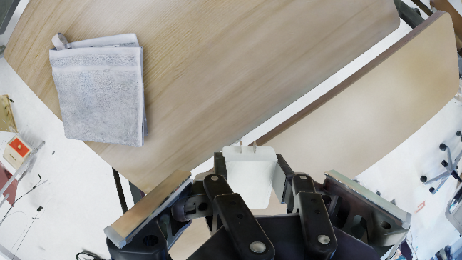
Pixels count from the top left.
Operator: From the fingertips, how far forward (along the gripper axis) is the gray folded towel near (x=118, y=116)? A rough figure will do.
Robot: 8 inches
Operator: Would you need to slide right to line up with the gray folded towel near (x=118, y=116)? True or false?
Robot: false
